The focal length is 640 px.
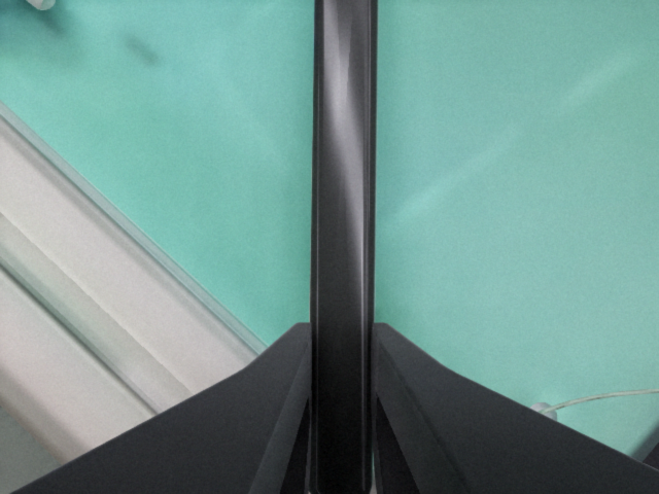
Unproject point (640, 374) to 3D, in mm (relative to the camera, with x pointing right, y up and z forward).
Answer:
(77, -31, 159)

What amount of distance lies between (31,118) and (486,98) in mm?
117

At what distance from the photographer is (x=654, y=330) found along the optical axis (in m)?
0.159

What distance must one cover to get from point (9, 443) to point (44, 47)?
107 millimetres

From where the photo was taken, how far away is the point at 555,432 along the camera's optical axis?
61 mm

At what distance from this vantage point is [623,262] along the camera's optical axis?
16.0 centimetres

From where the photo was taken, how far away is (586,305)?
0.161 m

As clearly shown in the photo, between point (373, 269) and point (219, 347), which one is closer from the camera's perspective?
point (373, 269)

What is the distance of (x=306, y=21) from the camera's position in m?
0.167

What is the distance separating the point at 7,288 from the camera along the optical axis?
0.149 meters

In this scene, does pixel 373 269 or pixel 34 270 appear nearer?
pixel 373 269

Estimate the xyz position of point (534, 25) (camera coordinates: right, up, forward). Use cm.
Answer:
(5.2, 5.6, 16.3)

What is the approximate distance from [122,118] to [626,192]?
0.131 metres

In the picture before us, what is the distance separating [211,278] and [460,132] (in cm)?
7.4

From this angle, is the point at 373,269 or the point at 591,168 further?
the point at 591,168

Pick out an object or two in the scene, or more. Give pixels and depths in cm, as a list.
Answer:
- thin whitish wire (598, 396): 12.7 cm

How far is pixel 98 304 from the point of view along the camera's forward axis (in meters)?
0.148

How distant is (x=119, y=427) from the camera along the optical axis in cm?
14.7
